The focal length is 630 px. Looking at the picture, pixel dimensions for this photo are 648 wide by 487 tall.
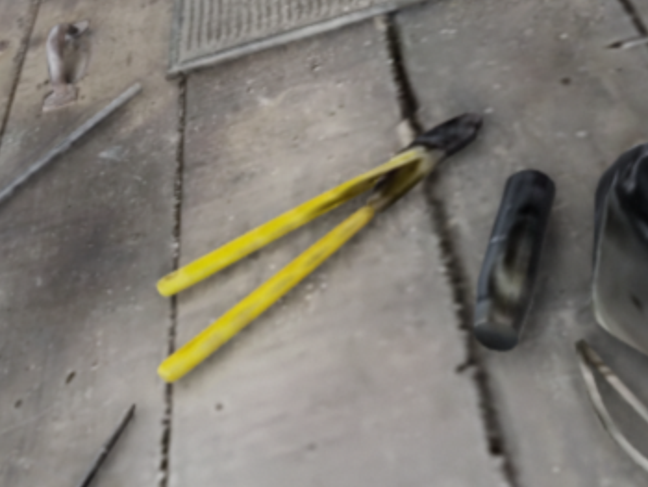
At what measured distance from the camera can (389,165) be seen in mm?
336

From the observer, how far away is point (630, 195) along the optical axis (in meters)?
0.249

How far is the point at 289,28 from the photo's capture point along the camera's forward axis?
0.450m

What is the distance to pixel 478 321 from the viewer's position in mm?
242

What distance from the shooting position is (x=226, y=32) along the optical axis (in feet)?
1.542

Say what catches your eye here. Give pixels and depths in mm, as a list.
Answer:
- long thin nail [121,423]: 290 mm
- yellow handled pliers [382,199]: 323 mm
- short black cylinder [523,197]: 270 mm

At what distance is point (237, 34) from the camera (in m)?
0.464

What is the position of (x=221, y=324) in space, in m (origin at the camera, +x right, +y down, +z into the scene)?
(-0.046, 0.040, 0.301)

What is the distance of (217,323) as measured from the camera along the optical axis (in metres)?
0.302

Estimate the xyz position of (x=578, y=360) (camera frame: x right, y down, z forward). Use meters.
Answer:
(0.102, 0.047, 0.238)

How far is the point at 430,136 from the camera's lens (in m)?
0.340
